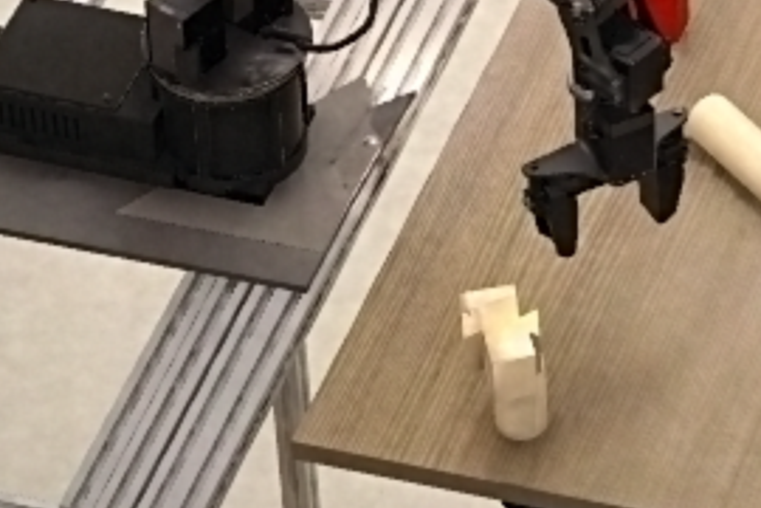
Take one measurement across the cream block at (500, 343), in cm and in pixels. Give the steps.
Physical span ≈ 4.2 cm
Edges: (465, 347), (541, 340)
Span in the image = sqrt((541 - 465)^2 + (347 - 340)^2) = 76 px
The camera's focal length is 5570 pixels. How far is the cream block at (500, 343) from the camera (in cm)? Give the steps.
Depth = focal length * physical span / span in the image = 5570 * 4.2 / 76 = 307.8 cm
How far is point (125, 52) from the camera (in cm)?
331.7
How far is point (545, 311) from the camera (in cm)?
321.1
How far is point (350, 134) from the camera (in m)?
3.334
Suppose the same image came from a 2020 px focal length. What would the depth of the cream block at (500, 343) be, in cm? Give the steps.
Depth = focal length * physical span / span in the image = 2020 * 4.2 / 76 = 111.6 cm
